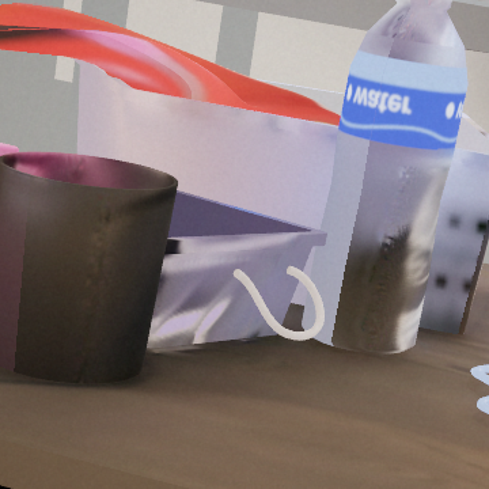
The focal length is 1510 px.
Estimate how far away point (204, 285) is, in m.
0.812
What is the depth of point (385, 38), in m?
0.836
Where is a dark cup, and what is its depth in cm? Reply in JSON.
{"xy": [52, 304], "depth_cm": 71.3}
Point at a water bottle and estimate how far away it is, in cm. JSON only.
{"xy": [417, 118], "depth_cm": 83.3}
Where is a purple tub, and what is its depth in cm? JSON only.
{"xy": [242, 257], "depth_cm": 82.4}
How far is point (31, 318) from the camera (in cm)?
71.6
